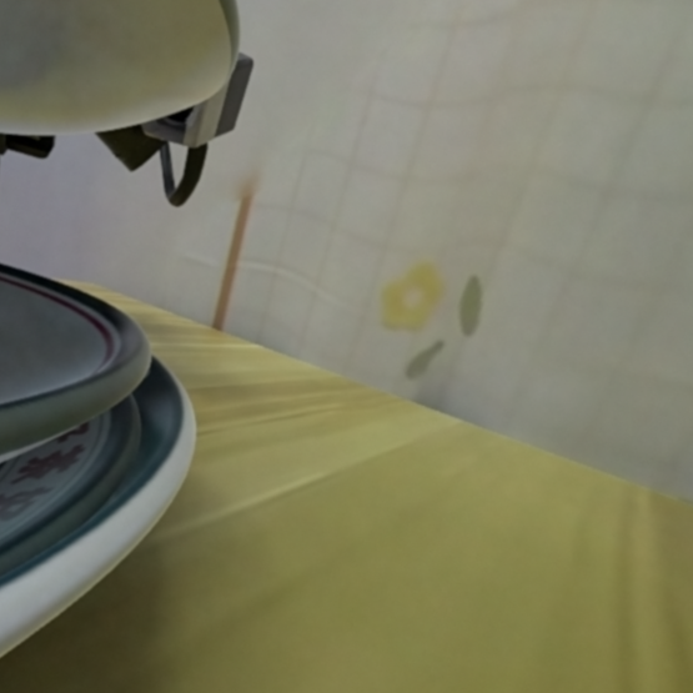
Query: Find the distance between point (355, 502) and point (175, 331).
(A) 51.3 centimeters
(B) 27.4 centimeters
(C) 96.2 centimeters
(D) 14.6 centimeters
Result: B
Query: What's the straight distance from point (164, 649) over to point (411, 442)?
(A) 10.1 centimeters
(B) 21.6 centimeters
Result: B
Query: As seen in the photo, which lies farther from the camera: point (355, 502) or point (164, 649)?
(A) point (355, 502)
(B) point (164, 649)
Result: A
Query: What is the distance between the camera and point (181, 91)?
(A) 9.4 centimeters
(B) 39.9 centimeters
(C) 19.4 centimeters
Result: A
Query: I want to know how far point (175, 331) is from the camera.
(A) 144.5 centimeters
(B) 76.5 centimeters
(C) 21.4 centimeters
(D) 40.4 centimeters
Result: D
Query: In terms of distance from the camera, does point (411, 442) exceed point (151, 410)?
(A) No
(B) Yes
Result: B
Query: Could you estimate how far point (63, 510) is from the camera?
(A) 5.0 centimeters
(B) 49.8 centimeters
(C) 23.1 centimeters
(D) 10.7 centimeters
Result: A
